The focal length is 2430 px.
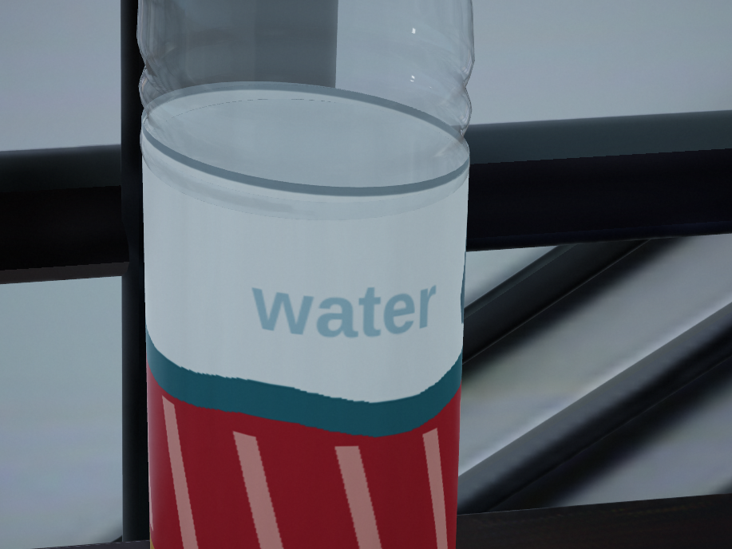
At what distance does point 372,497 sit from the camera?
1.525ft

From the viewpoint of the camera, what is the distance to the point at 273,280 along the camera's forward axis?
1.459ft

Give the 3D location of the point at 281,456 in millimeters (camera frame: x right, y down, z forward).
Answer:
(-16, 34, 458)

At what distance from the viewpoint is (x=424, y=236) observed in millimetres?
451

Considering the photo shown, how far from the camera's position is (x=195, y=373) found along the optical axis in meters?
0.46

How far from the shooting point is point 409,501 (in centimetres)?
47.1

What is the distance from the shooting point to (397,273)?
0.45 metres

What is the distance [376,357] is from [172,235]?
44 mm

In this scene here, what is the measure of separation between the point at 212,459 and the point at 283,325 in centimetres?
3.3

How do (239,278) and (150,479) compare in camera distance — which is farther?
(150,479)

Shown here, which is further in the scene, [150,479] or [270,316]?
[150,479]

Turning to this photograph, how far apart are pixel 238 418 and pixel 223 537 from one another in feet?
0.09

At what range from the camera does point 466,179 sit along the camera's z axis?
46.3 cm

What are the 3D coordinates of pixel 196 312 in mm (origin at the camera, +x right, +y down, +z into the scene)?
(-32, 7, 454)

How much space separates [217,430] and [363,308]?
38mm

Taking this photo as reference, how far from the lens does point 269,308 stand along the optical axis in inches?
17.59

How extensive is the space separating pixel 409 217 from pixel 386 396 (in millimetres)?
36

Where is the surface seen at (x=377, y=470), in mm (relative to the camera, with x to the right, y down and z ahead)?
(2, 37, 463)

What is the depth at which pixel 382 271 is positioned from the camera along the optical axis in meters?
0.45

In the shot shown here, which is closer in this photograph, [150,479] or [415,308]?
[415,308]
